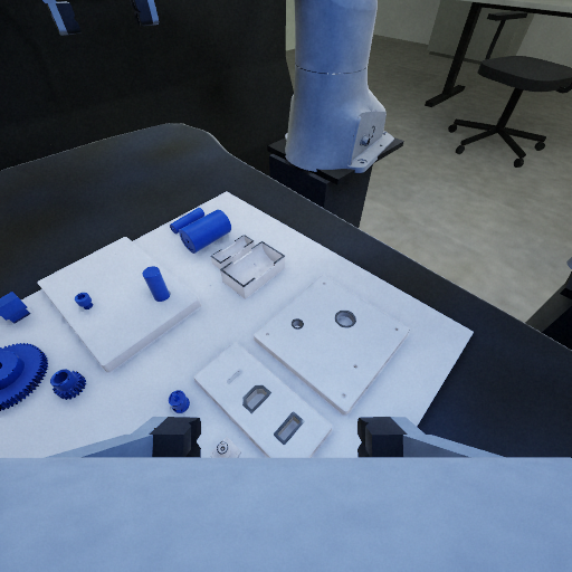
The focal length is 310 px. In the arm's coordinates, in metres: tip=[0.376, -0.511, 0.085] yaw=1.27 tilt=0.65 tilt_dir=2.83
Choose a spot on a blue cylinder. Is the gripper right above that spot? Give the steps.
Blue cylinder: at (159, 293)
Spot straight below the gripper: (281, 505)
Error right in the picture ~ -0.125 m
Error up in the picture ~ 0.174 m
Picture right, in the arm's axes = (cos(yaw), sin(yaw)) = (cos(1.27), sin(1.27)) = (0.296, 0.955)
Picture up, in the arm's axes = (-sin(yaw), cos(yaw)) = (-0.955, 0.296)
Move = error right * picture right + error up * picture up = -0.125 * (0.296, 0.955) + 0.174 * (-0.955, 0.296) = (-0.203, -0.068) m
Goal = tip + move = (0.376, -0.511) + (-0.203, -0.068) = (0.173, -0.579) m
Length of the move = sqrt((-0.203)**2 + (-0.068)**2) = 0.214 m
Lined up (within 0.02 m)? 0.214 >= 0.02, so no
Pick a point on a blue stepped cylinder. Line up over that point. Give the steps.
Blue stepped cylinder: at (175, 399)
Spot straight below the gripper: (281, 505)
Error right in the picture ~ -0.087 m
Error up in the picture ~ 0.069 m
Picture right, in the arm's axes = (cos(yaw), sin(yaw)) = (cos(1.27), sin(1.27)) = (0.296, 0.955)
Picture up, in the arm's axes = (-sin(yaw), cos(yaw)) = (-0.955, 0.296)
Move = error right * picture right + error up * picture up = -0.087 * (0.296, 0.955) + 0.069 * (-0.955, 0.296) = (-0.092, -0.063) m
Goal = tip + move = (0.376, -0.511) + (-0.092, -0.063) = (0.284, -0.574) m
Length of the move = sqrt((-0.092)**2 + (-0.063)**2) = 0.112 m
Already lined up (within 0.02 m)? 0.112 >= 0.02, so no
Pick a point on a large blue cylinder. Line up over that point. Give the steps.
Large blue cylinder: at (194, 239)
Spot straight below the gripper: (281, 505)
Error right in the picture ~ -0.105 m
Error up in the picture ~ 0.258 m
Picture right, in the arm's axes = (cos(yaw), sin(yaw)) = (cos(1.27), sin(1.27)) = (0.296, 0.955)
Picture up, in the arm's axes = (-sin(yaw), cos(yaw)) = (-0.955, 0.296)
Move = error right * picture right + error up * picture up = -0.105 * (0.296, 0.955) + 0.258 * (-0.955, 0.296) = (-0.277, -0.024) m
Goal = tip + move = (0.376, -0.511) + (-0.277, -0.024) = (0.099, -0.535) m
Length of the move = sqrt((-0.277)**2 + (-0.024)**2) = 0.278 m
Already lined up (within 0.02 m)? 0.278 >= 0.02, so no
